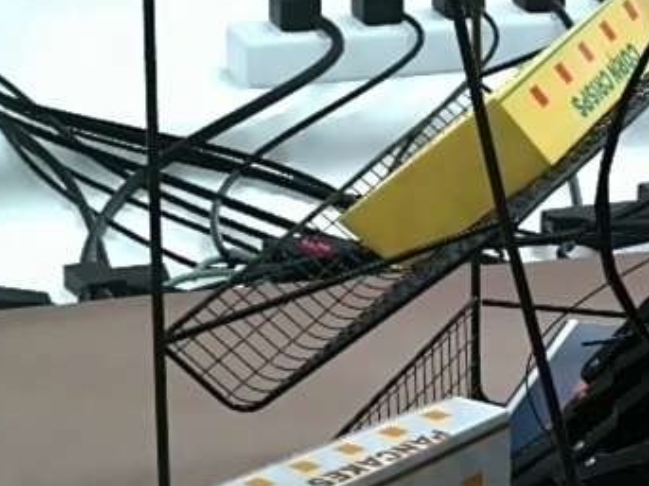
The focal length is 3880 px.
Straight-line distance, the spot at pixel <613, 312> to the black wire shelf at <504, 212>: 44 cm.
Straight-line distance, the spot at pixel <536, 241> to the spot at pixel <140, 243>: 22 cm.
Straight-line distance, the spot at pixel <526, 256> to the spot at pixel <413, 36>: 39 cm.
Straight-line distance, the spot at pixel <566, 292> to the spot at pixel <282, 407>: 22 cm.
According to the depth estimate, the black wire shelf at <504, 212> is 135 cm from the camera.
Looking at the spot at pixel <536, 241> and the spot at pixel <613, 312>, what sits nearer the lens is the spot at pixel <613, 312>.
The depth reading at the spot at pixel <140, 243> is 213 cm.
